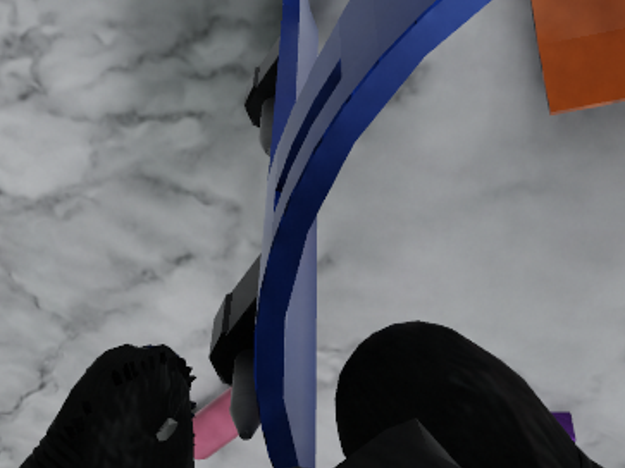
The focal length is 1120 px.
> what is distance of the surface at (269, 427) to the camera
About 15.1 cm.
> Let me know the depth of the surface at (136, 451).
About 13.2 cm.
> So how far is the surface at (424, 133) from the surface at (169, 439)?
About 21.5 cm.
> What's the distance to the surface at (169, 439) from the camera position?
About 13.5 cm.
> Say the depth of the surface at (424, 133).
About 33.6 cm.
> I'd like to know the distance between the surface at (465, 186) and the surface at (274, 272).
About 21.5 cm.
> Depth order question: does the surface at (274, 272) come after the surface at (465, 186) going away from the camera?
No.
> Give me the range from the camera to the surface at (86, 162).
About 34.2 cm.
